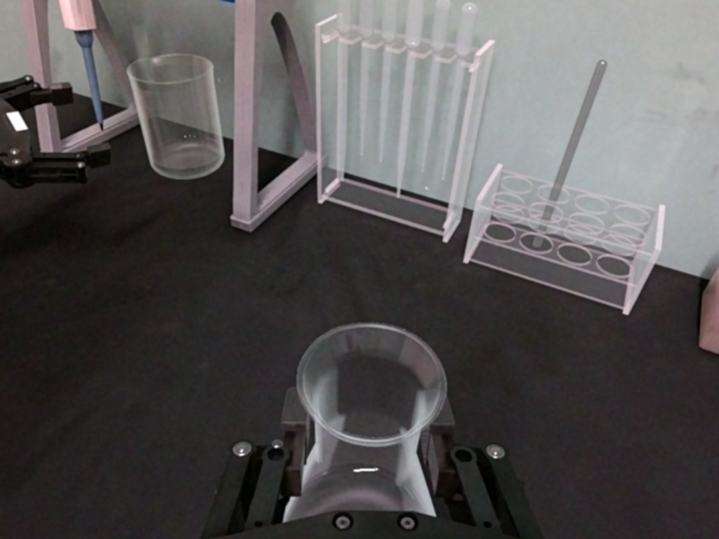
- depth reading for the spot at (196, 318): 18 inches
- further back: the clear glass beaker at pixel (175, 128) or the low test tube rack at pixel (624, 278): the clear glass beaker
- viewer distance to the tall clear rack at pixel (427, 219): 22 inches
- true distance the tall clear rack at pixel (427, 219) to the low test tube rack at pixel (624, 278): 8 inches
